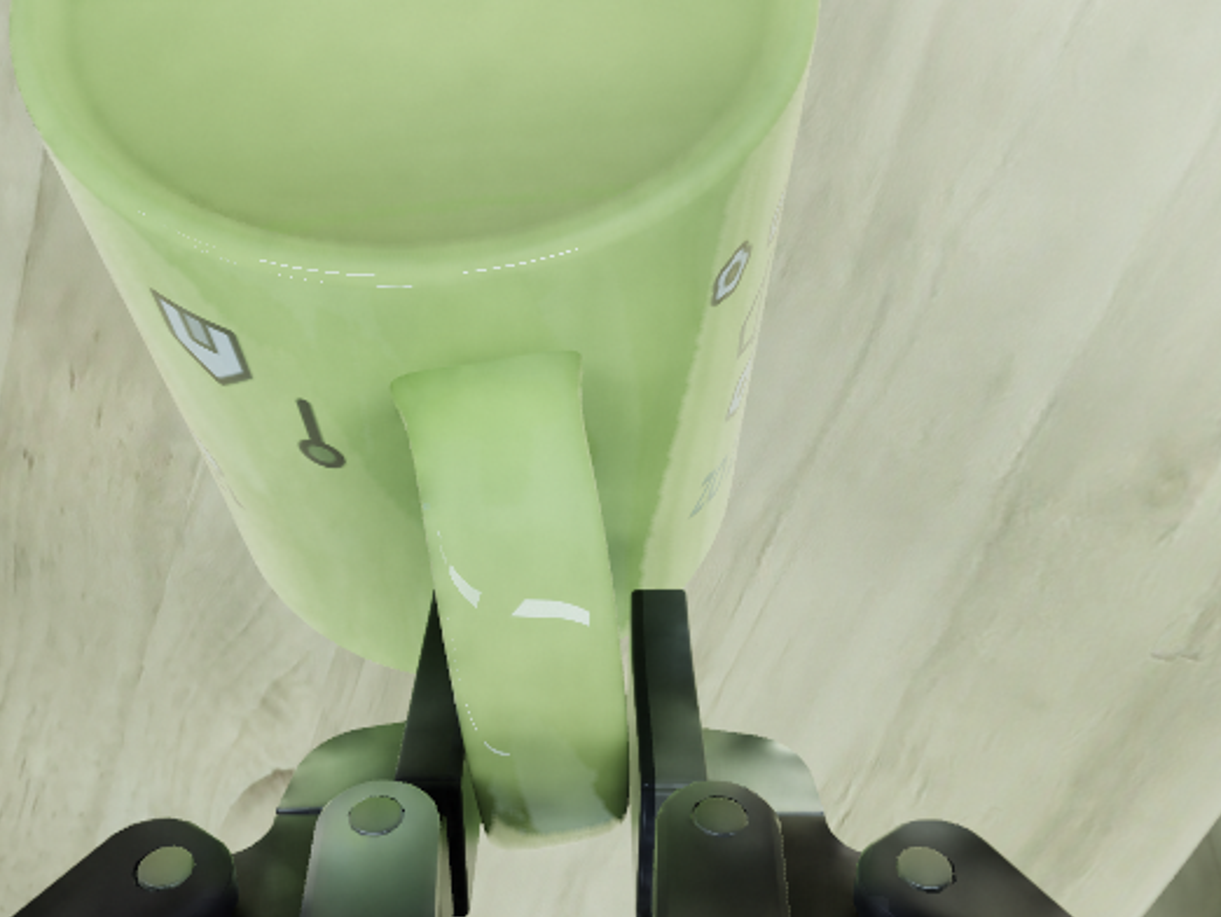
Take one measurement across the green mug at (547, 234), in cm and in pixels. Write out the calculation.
True span ≈ 7.8 cm
Edge pixels: (184, 419), (802, 106)
Apparent span = √((802 - 184)² + (419 - 106)²) = 693 px
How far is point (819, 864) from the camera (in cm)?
12.1
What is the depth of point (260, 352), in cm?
12.3
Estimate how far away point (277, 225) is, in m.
0.115
